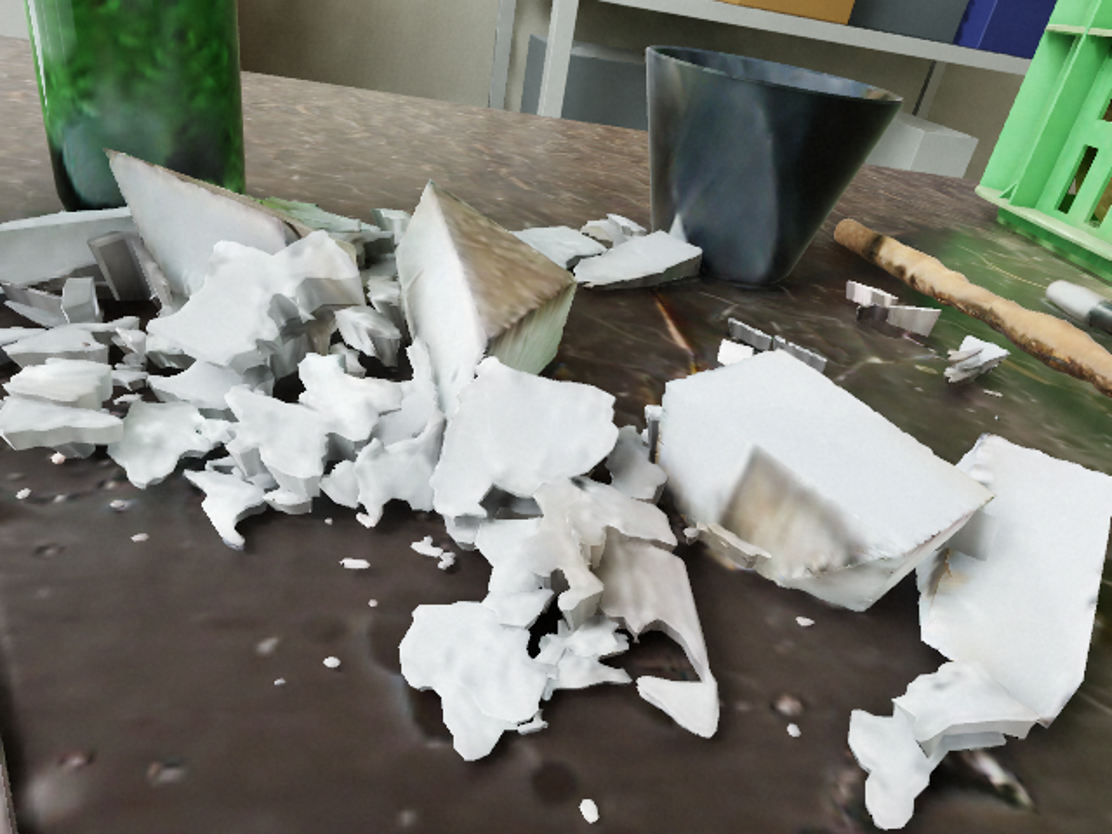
(1) Whats the length of the white block located at column 793, row 424
In centimeters, please. Leave out the unit.
Solution: 5.3
(2) How far does the white block located at column 793, row 424 lie from the point of view of this shot (centimeters)? Leave out the unit.
Solution: 14.1
